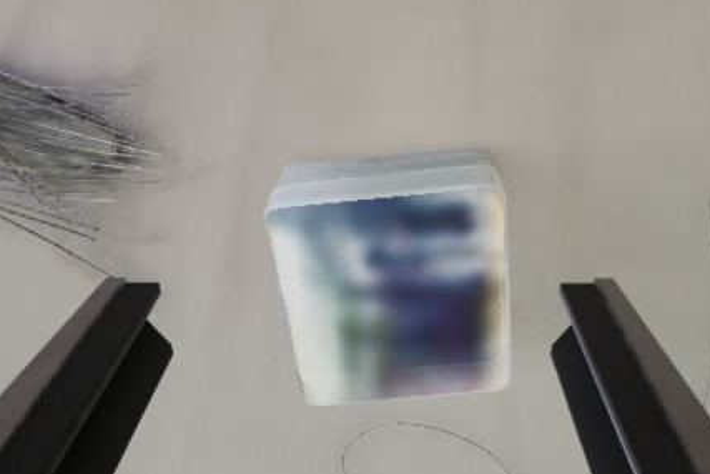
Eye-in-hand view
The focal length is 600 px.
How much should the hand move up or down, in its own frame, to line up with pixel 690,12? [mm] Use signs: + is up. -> 57
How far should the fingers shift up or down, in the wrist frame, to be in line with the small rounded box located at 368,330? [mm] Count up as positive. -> -33
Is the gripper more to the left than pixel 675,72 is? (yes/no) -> Yes.
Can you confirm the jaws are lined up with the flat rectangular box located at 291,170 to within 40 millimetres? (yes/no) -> Yes.
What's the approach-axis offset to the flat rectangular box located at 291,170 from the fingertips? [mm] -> 42
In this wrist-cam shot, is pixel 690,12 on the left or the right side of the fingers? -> right
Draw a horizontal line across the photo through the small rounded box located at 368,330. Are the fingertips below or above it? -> Above.
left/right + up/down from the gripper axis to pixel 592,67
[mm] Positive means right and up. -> 67, 41
